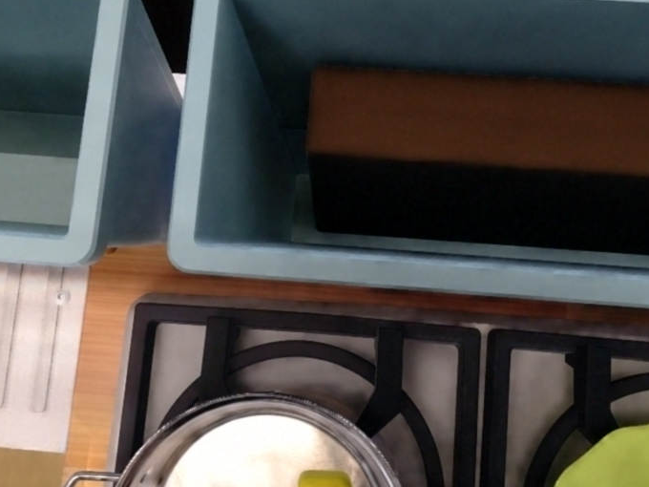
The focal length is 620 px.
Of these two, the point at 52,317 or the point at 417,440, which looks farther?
the point at 52,317

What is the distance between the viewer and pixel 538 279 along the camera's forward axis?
9.7cm

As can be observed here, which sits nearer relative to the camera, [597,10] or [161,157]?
[597,10]

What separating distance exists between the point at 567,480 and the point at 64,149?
206 mm

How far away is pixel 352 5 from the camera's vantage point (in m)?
0.112

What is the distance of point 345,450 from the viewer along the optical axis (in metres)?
0.220

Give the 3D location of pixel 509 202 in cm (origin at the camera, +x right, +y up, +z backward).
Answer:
(4.6, 1.0, -15.8)

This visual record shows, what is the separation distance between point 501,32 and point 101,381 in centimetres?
21.2

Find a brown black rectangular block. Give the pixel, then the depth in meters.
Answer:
(618, 171), 0.129 meters

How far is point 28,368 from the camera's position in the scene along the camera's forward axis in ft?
0.849

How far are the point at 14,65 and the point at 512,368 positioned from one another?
7.85 inches

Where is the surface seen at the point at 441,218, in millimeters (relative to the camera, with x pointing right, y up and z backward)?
(34, 7, -181)

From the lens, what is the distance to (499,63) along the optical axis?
129 millimetres

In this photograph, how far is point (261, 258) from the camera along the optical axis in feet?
0.321

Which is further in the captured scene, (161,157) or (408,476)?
(408,476)

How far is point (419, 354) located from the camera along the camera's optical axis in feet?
0.810

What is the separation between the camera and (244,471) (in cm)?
21.9

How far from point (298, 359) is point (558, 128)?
0.487 feet
